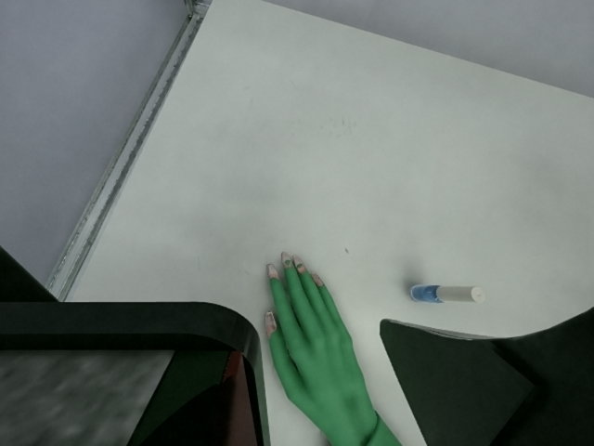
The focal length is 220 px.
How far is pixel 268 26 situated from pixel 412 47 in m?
0.281

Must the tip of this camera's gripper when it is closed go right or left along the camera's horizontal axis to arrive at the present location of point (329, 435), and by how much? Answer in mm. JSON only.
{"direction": "right", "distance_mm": 26}

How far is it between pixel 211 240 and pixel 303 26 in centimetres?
42.7

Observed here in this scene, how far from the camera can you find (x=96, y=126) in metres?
0.307

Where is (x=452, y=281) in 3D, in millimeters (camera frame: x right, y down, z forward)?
(213, 79, 304)

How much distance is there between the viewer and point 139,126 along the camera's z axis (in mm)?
322

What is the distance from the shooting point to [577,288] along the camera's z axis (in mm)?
327

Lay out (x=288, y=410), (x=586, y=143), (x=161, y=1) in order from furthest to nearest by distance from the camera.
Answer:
(x=586, y=143) → (x=161, y=1) → (x=288, y=410)

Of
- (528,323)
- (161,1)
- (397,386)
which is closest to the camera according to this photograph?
(397,386)

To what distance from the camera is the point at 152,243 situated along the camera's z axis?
0.872 ft

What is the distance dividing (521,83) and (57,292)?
32.81 inches

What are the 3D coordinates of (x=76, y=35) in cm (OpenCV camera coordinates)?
(-25.4, -21.6, 25.6)

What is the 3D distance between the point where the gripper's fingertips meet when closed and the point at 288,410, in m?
0.185

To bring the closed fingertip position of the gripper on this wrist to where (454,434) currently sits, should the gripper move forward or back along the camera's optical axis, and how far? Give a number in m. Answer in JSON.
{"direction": "back", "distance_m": 0.055}

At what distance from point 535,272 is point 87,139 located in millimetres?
657

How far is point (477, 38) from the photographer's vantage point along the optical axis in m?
0.414

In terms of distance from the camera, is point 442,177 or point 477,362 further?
point 442,177

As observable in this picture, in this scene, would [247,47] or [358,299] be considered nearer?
[358,299]

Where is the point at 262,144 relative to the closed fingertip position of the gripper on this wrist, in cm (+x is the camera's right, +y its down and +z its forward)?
(-5.7, -16.5, 20.1)

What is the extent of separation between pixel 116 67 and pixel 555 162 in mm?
733

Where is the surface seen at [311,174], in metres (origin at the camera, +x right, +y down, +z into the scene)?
(0.021, -0.071, 0.323)

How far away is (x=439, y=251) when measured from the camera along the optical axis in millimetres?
314

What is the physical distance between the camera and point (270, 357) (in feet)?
0.812

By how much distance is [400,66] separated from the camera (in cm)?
41.7

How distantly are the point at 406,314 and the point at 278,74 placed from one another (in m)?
0.411

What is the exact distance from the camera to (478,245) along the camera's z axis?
32.6cm

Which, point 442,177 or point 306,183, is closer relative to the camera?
point 306,183
